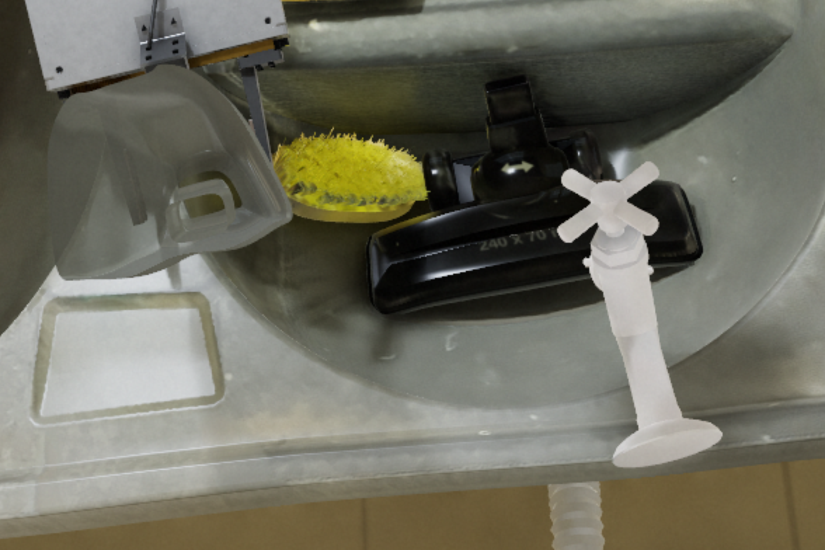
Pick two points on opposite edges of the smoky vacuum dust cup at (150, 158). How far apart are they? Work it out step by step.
Physical size ~ 9.6 cm
Opposite edges: (128, 80), (180, 260)
Apparent size = sqrt((180 - 128)**2 + (260 - 80)**2) = 187 px
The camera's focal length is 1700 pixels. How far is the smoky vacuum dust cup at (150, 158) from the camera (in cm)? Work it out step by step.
Depth = focal length * physical size / apparent size = 1700 * 9.6 / 187 = 87.3 cm
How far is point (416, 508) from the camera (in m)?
1.806
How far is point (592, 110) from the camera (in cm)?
130.8
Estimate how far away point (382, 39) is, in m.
1.227
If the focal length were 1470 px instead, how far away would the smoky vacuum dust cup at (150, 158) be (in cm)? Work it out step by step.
Depth = focal length * physical size / apparent size = 1470 * 9.6 / 187 = 75.5 cm
